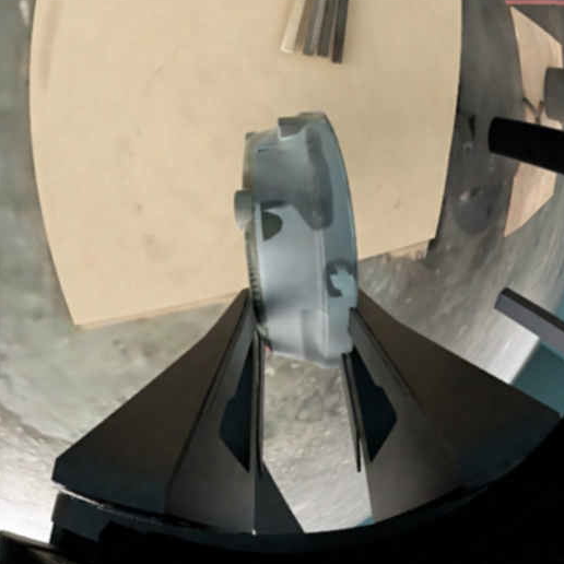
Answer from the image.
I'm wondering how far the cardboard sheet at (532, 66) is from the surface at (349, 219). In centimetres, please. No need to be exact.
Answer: 54
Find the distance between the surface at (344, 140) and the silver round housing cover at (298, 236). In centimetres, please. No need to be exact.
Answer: 15
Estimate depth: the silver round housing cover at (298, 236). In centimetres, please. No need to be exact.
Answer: 8
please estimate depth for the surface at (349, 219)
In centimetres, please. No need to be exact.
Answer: 7
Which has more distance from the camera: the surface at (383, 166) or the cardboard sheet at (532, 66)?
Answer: cardboard sheet at (532, 66)
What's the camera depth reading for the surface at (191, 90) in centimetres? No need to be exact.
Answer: 13
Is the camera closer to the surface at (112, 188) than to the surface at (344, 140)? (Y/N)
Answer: Y
